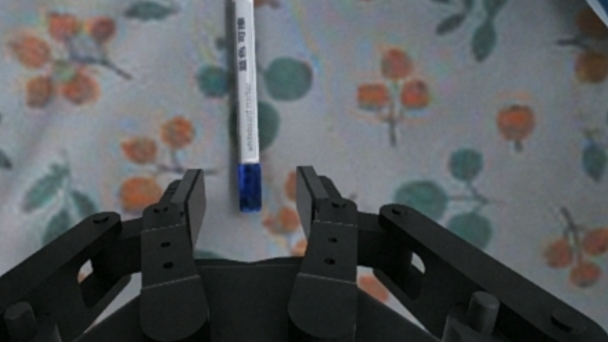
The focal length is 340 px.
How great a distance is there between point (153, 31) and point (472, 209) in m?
0.253

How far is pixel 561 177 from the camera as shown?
265 mm

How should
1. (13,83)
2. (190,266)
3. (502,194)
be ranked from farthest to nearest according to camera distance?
1. (502,194)
2. (13,83)
3. (190,266)

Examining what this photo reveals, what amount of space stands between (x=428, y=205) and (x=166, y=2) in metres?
0.228

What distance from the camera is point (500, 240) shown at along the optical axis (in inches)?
10.33

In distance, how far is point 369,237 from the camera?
0.114 meters

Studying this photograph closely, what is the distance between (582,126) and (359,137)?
152 millimetres

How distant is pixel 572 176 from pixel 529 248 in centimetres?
5.7

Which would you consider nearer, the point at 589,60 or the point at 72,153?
the point at 72,153

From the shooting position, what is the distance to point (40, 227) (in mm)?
209

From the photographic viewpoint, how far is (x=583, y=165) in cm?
26.7

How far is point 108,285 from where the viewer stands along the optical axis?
9.9cm

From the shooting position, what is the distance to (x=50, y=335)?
0.221 feet

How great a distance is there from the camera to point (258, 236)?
235mm

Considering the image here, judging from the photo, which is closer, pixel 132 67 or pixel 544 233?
pixel 132 67

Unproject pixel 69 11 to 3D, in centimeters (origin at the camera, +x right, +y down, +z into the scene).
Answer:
(-15.9, -10.8, 20.1)

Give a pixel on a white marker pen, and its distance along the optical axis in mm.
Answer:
(241, 4), 205 mm

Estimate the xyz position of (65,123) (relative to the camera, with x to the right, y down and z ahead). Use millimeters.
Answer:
(-164, -32, 206)
